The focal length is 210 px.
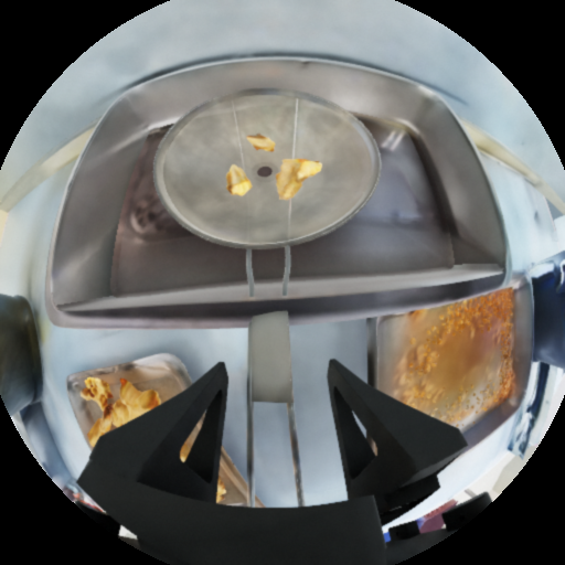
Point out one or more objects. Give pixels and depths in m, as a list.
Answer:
- mesh strainer (356, 166): 0.195 m

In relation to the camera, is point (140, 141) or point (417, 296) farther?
point (140, 141)

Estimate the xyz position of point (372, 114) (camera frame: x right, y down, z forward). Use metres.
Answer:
(0.150, -0.282, 0.248)

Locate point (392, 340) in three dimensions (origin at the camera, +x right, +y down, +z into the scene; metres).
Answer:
(0.127, 0.067, 0.213)

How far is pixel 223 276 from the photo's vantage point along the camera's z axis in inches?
8.43

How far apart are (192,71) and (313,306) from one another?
1.103 ft

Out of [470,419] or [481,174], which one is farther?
[470,419]

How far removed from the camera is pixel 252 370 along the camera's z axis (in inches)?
4.10

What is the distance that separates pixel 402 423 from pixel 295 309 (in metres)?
0.087

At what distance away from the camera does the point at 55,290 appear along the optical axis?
121 mm

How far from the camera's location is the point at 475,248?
0.186 metres

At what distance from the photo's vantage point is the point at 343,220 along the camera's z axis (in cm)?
16.3

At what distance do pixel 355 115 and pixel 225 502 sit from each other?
62.8 centimetres

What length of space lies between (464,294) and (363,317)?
102mm

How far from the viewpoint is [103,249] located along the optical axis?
187 mm

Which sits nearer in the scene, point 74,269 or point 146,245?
point 74,269

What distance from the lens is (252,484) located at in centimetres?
6.8

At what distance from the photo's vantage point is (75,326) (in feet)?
0.373
